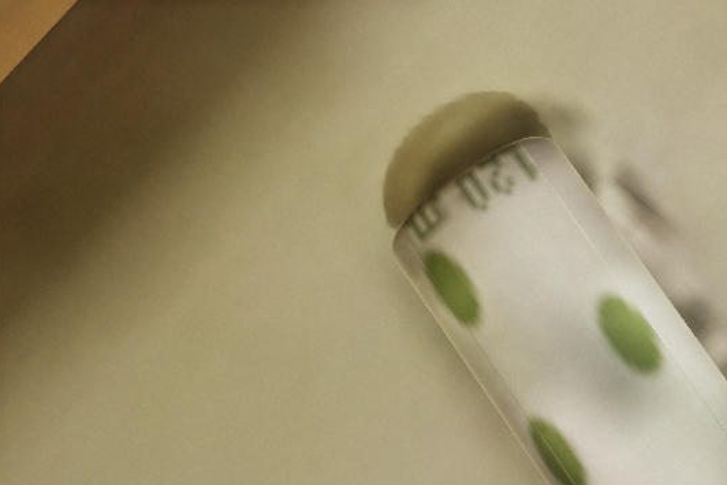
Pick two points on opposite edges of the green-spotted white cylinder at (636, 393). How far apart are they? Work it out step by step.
Actual span ≈ 3.6 cm
Endpoints: (535, 466), (702, 347)
Span in the image = √((702 - 535)² + (466 - 347)²) = 205 px
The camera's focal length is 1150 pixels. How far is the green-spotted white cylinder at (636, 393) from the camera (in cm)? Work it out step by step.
Distance from the camera = focal length × actual span / span in the image = 1150 × 3.6 / 205 = 20.2 cm
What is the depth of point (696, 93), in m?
0.233
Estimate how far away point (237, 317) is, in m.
0.234
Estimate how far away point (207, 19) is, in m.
0.242
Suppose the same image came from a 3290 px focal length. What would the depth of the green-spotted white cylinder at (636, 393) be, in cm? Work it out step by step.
Distance from the camera = focal length × actual span / span in the image = 3290 × 3.6 / 205 = 57.8 cm
